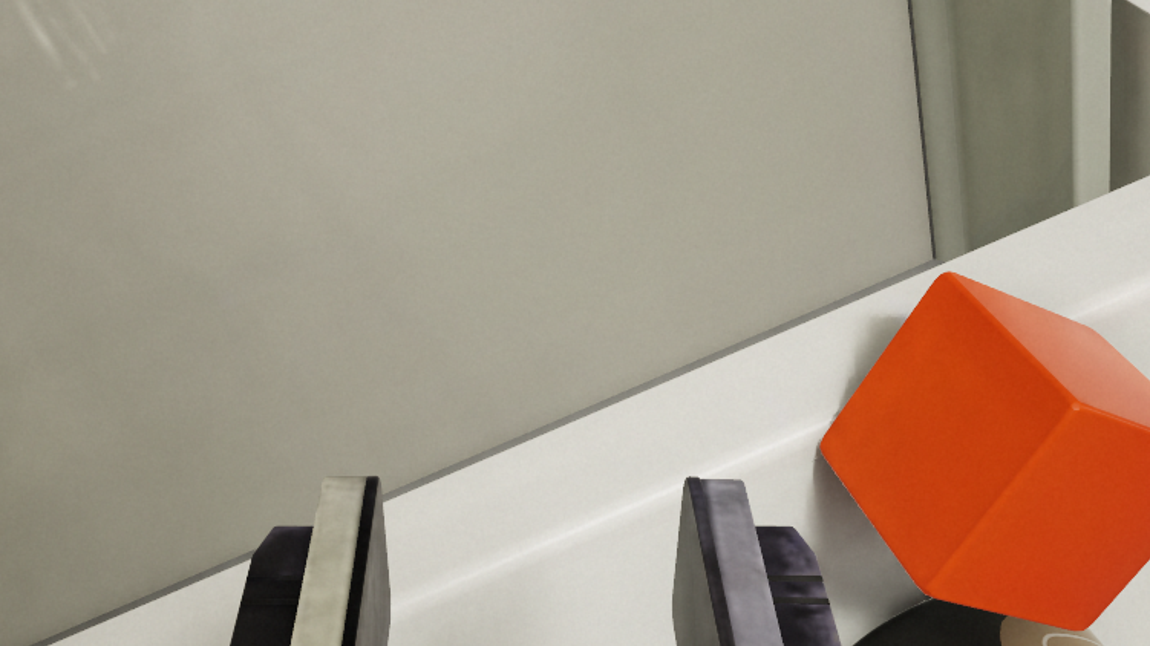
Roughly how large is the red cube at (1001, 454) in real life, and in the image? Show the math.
True span ~ 6.9 cm
Edges: (884, 350), (1135, 573)
Span in the image = sqrt((1135 - 884)**2 + (573 - 350)**2) = 336 px
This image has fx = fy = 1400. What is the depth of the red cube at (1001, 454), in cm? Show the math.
Distance from the camera = focal length * true span / span in the image = 1400 * 6.9 / 336 = 28.8 cm
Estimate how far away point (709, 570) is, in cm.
14.3
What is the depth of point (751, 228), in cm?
52.0
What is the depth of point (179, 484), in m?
0.517
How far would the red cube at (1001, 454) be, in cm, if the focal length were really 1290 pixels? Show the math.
Distance from the camera = focal length * true span / span in the image = 1290 * 6.9 / 336 = 26.5 cm
